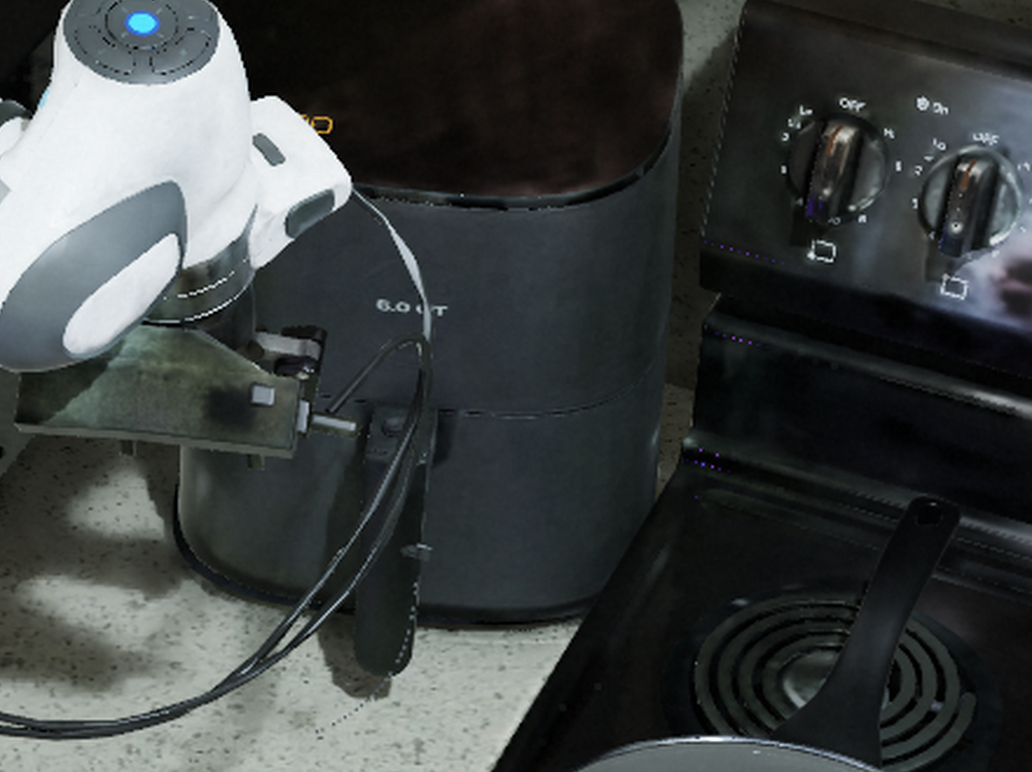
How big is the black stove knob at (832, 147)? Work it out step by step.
True span ≈ 5.4 cm
Endpoints: (819, 114), (858, 210)
Span in pixels = √((858 − 819)² + (210 − 114)²) = 104 px
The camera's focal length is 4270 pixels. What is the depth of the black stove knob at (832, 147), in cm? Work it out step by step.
Distance from the camera = focal length × true span ÷ span in pixels = 4270 × 5.4 ÷ 104 = 221.7 cm
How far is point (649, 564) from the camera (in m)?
2.32
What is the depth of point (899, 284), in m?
2.26
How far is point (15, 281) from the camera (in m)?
1.86
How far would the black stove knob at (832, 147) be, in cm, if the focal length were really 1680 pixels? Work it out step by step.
Distance from the camera = focal length × true span ÷ span in pixels = 1680 × 5.4 ÷ 104 = 87.2 cm
